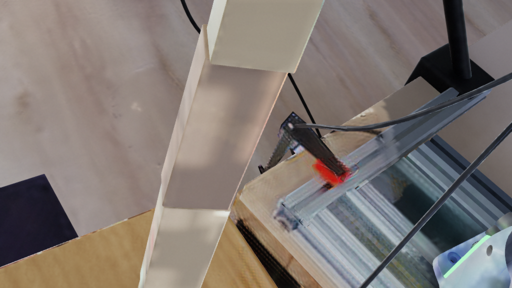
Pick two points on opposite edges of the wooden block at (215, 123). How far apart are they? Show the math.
Physical size ~ 2.8 cm
Edge pixels: (178, 113), (260, 136)
Size in pixels = sqrt((260 - 178)**2 + (136 - 113)**2) = 85 px
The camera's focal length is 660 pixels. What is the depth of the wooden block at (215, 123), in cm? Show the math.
Depth = focal length * physical size / size in pixels = 660 * 2.8 / 85 = 21.7 cm
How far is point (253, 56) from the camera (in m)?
0.181
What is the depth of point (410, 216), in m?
0.770
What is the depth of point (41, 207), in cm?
100.5
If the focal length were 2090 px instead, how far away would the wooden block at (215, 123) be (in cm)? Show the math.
Depth = focal length * physical size / size in pixels = 2090 * 2.8 / 85 = 68.8 cm
